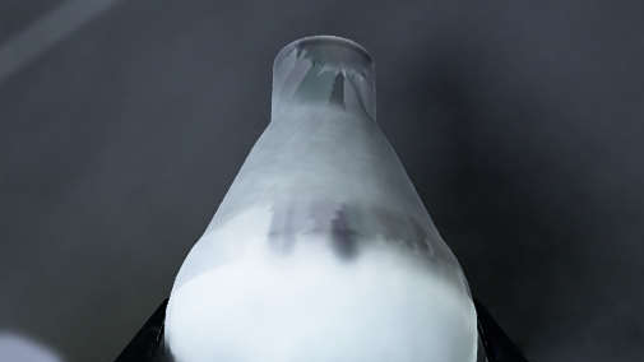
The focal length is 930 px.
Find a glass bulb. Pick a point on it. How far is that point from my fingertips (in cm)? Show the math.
Where the fingertips would meet: pixel (321, 302), depth: about 18.2 cm
Glass bulb: pixel (287, 297), depth: about 14.5 cm
Forward = object depth - fingertip depth = 14.5 - 18.2 = -3.7 cm
Right of the fingertips: about -0.5 cm
Down from the fingertips: about -0.4 cm
Total distance = sqrt(forward^2 + right^2 + down^2) = sqrt((-3.7)^2 + (-0.5)^2 + (-0.4)^2) = 3.8 cm
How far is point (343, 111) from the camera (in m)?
0.18
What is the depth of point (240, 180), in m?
0.17
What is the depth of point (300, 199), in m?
0.16
